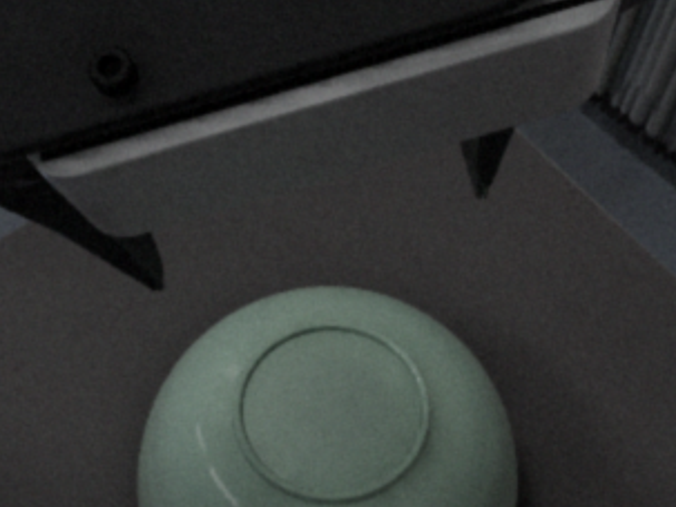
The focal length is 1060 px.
which is nearer, point (275, 126) or the green bowl @ (291, 479)
Point (275, 126) is in front.
Point (523, 81): more than 70 mm from the lens or not?
yes
Can you tell me whether point (541, 454) or point (438, 454) is closer to the camera?
Point (438, 454), by the look of it.
